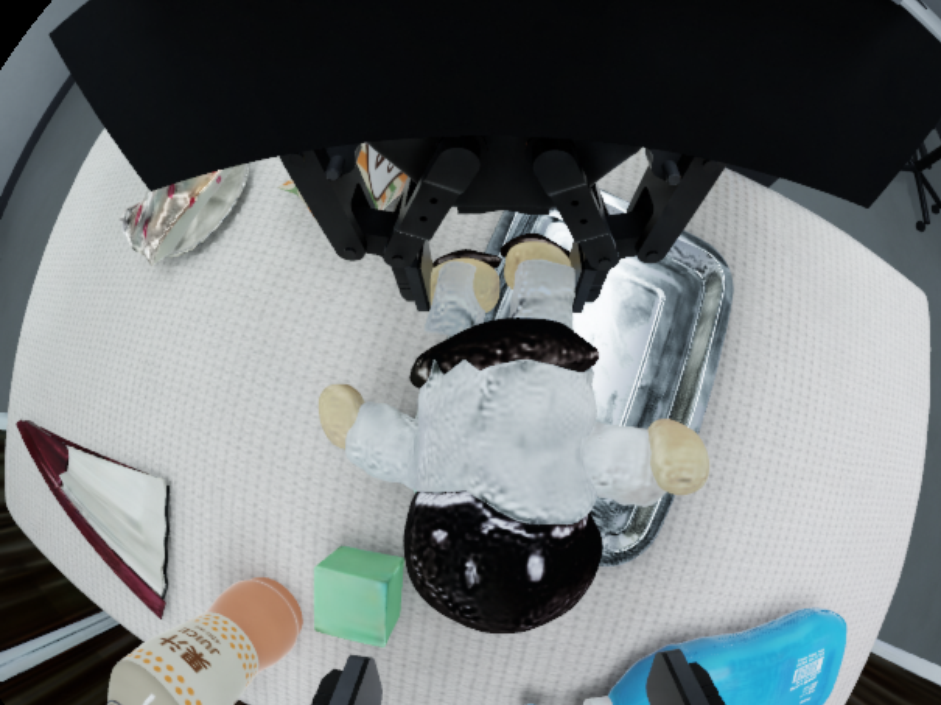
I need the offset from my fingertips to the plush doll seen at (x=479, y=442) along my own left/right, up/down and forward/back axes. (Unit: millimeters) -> 12 to the left, 63 up, 43 forward
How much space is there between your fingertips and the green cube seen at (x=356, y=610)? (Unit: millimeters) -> 154
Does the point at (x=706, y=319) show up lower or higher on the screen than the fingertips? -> higher
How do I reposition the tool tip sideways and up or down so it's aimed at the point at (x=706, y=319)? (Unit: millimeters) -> 155 to the right, 108 up
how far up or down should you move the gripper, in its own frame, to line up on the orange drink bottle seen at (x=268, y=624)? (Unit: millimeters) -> 95 down
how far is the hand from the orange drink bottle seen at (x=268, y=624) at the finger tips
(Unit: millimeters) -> 213
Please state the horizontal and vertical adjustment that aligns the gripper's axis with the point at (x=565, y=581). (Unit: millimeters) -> 20 to the right, 7 up
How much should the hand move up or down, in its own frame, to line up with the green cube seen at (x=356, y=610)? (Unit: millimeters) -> 70 down
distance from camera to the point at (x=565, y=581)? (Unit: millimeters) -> 142
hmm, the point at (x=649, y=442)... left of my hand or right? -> right
